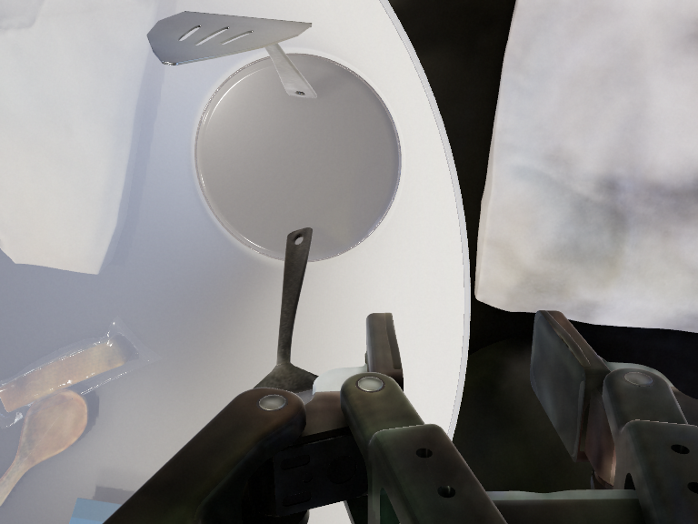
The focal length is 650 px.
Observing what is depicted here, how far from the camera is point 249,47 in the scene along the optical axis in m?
0.222

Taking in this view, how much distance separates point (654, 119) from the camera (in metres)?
0.420

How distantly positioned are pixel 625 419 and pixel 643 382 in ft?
0.050

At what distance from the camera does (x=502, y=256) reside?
0.462 m

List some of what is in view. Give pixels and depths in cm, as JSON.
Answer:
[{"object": "pie server", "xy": [187, 48], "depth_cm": 21.4}]

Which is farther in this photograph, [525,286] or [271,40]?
[525,286]

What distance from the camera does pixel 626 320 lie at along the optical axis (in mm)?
475

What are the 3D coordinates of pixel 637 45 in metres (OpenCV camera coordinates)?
(0.182, -0.136, 0.408)

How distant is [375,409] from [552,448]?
8.42 inches

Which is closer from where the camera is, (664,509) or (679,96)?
(664,509)

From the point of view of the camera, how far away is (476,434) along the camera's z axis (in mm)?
353

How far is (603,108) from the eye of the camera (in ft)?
1.384

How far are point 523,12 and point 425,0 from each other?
6.6 cm

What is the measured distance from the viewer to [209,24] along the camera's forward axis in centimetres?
25.7

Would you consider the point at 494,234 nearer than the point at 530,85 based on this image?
No

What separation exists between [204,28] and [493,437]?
0.790 feet

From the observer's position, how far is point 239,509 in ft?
0.334

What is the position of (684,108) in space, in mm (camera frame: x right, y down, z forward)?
(216, -99, 416)
